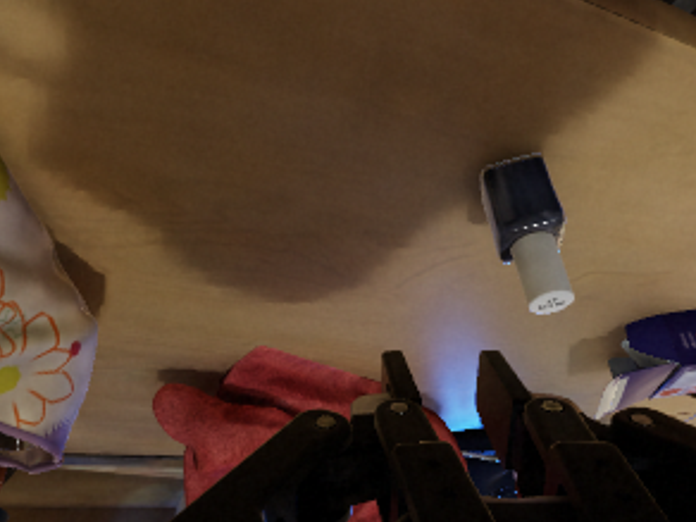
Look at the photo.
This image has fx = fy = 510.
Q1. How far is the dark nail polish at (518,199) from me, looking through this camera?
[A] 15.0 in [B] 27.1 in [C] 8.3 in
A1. C

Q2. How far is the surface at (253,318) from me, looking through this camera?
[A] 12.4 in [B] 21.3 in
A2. A

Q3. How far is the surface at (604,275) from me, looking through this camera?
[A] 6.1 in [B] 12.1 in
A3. B

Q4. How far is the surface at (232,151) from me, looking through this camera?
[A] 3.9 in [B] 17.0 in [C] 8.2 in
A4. C

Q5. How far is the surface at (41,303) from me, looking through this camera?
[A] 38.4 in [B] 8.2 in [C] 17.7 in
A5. B

